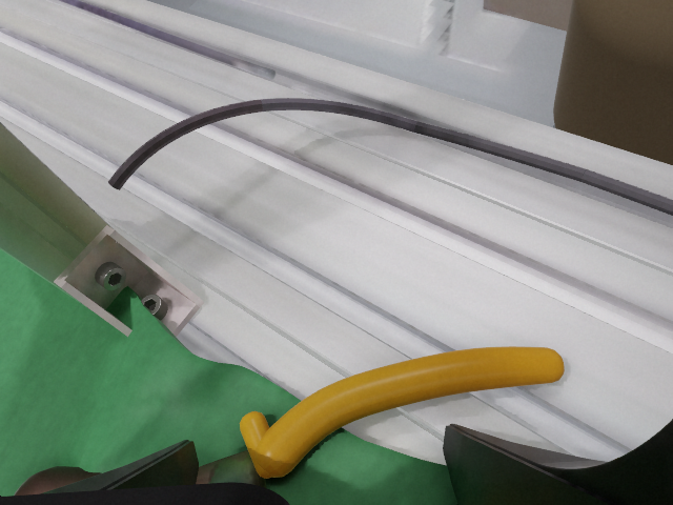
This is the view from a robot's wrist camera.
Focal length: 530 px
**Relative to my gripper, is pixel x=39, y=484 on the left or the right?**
Horizontally, pixel x=39, y=484 is offset from the gripper to the left.

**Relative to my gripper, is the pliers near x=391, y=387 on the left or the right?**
Horizontally, the pliers near x=391, y=387 are offset from the gripper to the right.

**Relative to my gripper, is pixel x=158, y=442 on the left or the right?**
Horizontally, pixel x=158, y=442 is offset from the gripper to the left.

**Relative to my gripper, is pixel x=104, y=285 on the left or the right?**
Horizontally, pixel x=104, y=285 is offset from the gripper to the left.

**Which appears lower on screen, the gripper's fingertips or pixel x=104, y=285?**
In the 2D image, the gripper's fingertips appear lower than pixel x=104, y=285.

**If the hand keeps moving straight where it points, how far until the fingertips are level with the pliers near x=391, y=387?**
The fingertips would draw even with the pliers near x=391, y=387 after a forward move of 1.3 cm.

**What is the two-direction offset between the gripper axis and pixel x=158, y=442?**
To center pixel x=158, y=442 on the tool axis, the gripper moves 5.3 cm left and 1.2 cm down.

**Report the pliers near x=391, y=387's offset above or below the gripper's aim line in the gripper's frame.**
To bring the jaws onto the pliers near x=391, y=387 vertically in the wrist view, the gripper should travel 0.9 cm up.

